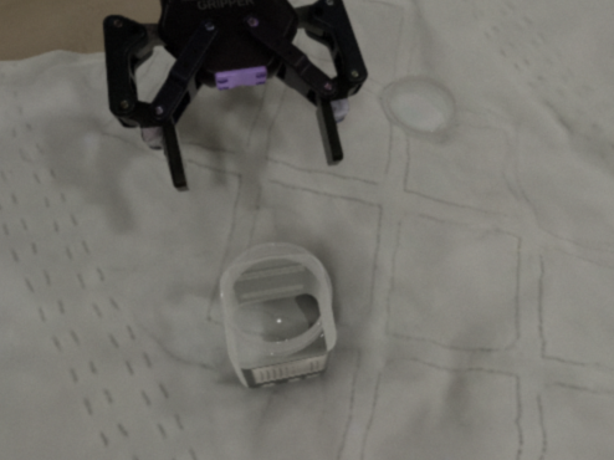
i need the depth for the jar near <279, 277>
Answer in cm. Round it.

37

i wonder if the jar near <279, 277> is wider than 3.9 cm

Yes

